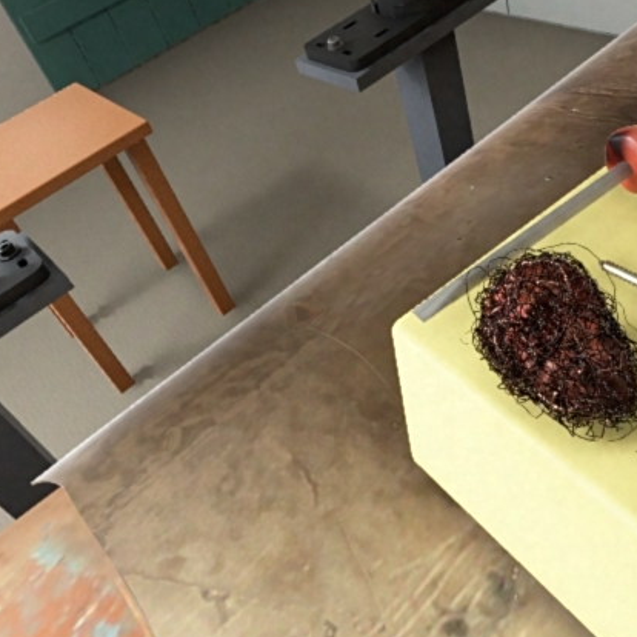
Of point (360, 591) and point (136, 511), the lower depth value goes to point (360, 591).
From the viewpoint of this photo, point (343, 490) is twelve inches away.
The distance from the camera to point (337, 116) exceeds that to point (433, 585) by sixty-nine inches.
Along the camera's viewing axis, point (377, 51) is twenty-two inches out.
Point (576, 373) sits seven inches from the camera.
Point (433, 585) lies at a distance from point (576, 373) of about five inches.
